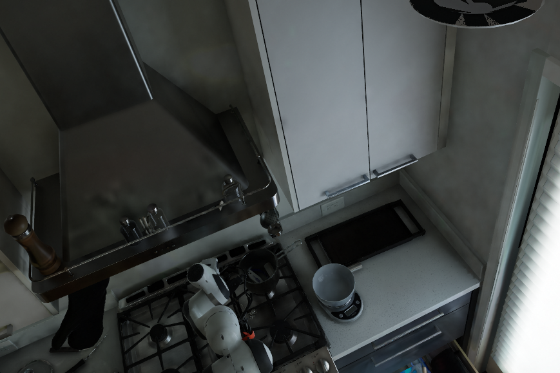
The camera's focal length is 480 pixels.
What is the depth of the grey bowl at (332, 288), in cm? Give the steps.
Actual span ≈ 18.1 cm
Opposite edges: (311, 285), (355, 285)
Span in the image = 355 - 311 = 44 px
Distance = focal length * actual span / span in the image = 480 * 18.1 / 44 = 197.5 cm
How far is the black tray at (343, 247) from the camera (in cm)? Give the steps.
Actual span ≈ 51.8 cm
Opposite edges: (313, 257), (413, 216)
Span in the image = sqrt((413 - 313)^2 + (257 - 216)^2) = 108 px
Distance = focal length * actual span / span in the image = 480 * 51.8 / 108 = 230.2 cm
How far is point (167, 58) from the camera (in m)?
1.597
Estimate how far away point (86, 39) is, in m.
1.222
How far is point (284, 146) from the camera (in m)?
1.569
